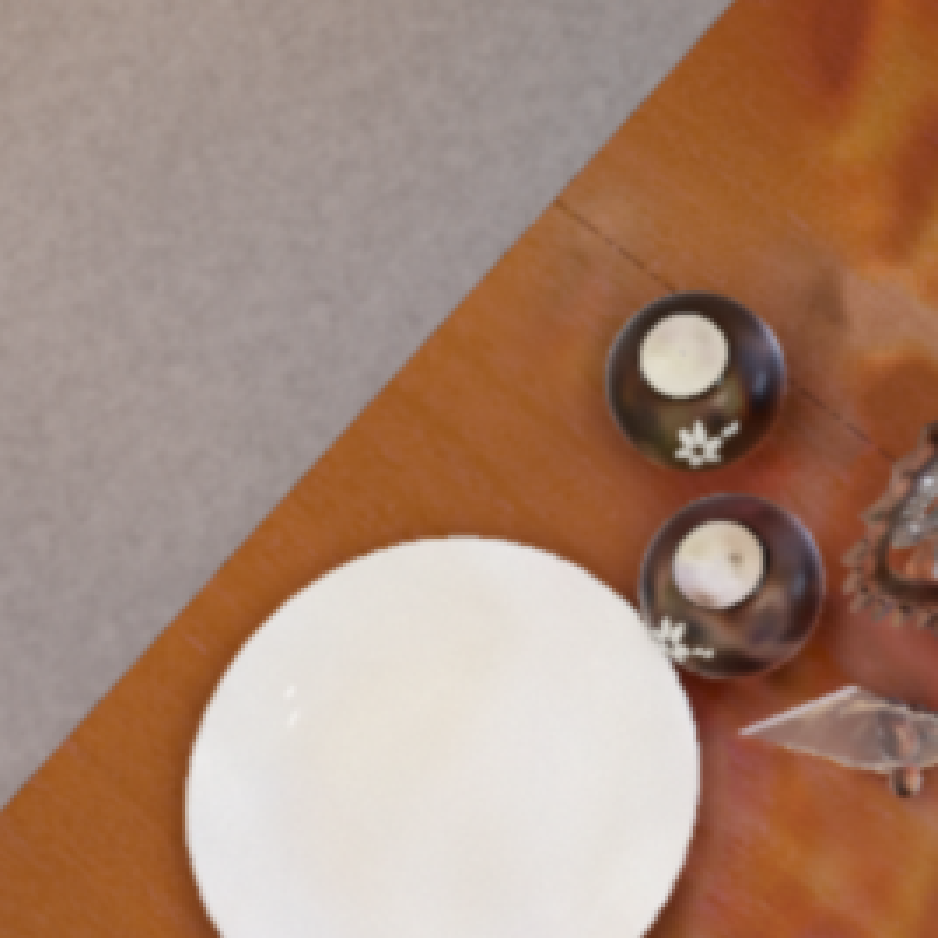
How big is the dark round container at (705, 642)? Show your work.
True span ~ 7.7 cm
Edges: (640, 586), (826, 586)
Span in the image = 826 - 640 = 186 px
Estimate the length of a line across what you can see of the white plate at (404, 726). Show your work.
True span ~ 21.9 cm
Edges: (185, 792), (700, 792)
Span in the image = 700 - 185 = 515 px
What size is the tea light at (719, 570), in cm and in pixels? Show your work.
True span ~ 4.0 cm
Edges: (719, 518), (719, 612)
Span in the image = 612 - 518 = 94 px
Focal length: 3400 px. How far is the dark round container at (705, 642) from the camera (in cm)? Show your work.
Distance = focal length * true span / span in the image = 3400 * 7.7 / 186 = 140.8 cm
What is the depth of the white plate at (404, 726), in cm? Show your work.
Distance = focal length * true span / span in the image = 3400 * 21.9 / 515 = 144.6 cm
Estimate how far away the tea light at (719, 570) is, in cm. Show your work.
Distance = focal length * true span / span in the image = 3400 * 4.0 / 94 = 144.7 cm
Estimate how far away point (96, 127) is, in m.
2.424
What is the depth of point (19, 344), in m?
2.386
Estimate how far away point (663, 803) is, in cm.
141.1
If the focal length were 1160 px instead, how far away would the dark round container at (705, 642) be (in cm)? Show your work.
Distance = focal length * true span / span in the image = 1160 * 7.7 / 186 = 48.0 cm
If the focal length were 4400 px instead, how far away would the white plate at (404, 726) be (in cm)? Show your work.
Distance = focal length * true span / span in the image = 4400 * 21.9 / 515 = 187.1 cm
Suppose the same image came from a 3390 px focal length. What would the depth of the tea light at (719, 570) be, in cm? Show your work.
Distance = focal length * true span / span in the image = 3390 * 4.0 / 94 = 144.3 cm
